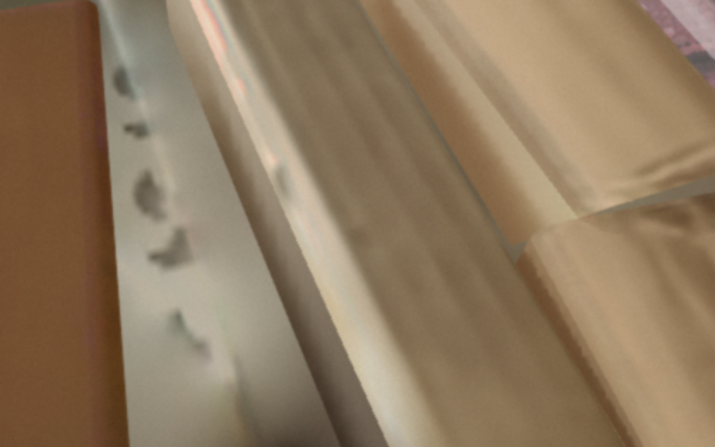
Q: Camera-to-pixel (x=83, y=98) range? I need it in centimeters. Tell me briefly.
A: About 9.1 cm.
Q: Say the depth of pixel (x=202, y=151). I need it in centimeters. Tell me briefly.
A: Looks like 13.1 cm.
Q: What is the true 3D distance from pixel (x=44, y=330) to pixel (x=202, y=151)? I need it in centimeters. Tell me briefly.
A: Estimated: 6.7 cm.
Q: How far into the scene is pixel (x=126, y=6), counting from the camera? I need it in centimeters. Tell me briefly.
A: Estimated at 14.8 cm.
Q: Estimate the distance between the camera and pixel (x=44, y=330). I need it in centimeters. Tell me briefly.
A: 7.2 cm.
Q: From the camera's viewpoint, is pixel (x=208, y=315) closer in than pixel (x=299, y=160)? Write 1 for yes and 0 for no.
A: 0
Q: How much distance separates the camera from pixel (x=581, y=392)? I need it in centimeters. Answer in a sentence.
A: That's 8.3 cm.
Q: Measure the straight-line distance from pixel (x=83, y=98) to pixel (x=299, y=160). I need it in centimeters. Answer in a sentence.
A: It's about 4.0 cm.
